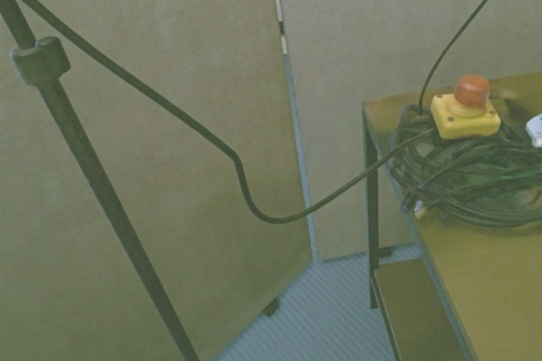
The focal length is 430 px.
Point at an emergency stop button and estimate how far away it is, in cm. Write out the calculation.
Position in the image: (462, 107)
Opposite edges: (429, 119), (491, 103)
Span in the image = √((491 − 429)² + (119 − 103)²) = 64 px
True span ≈ 8.5 cm
Distance from the camera = focal length × true span / span in the image = 430 × 8.5 / 64 = 57.1 cm
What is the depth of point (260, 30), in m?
0.762
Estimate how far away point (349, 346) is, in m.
0.986
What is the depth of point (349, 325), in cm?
102.8
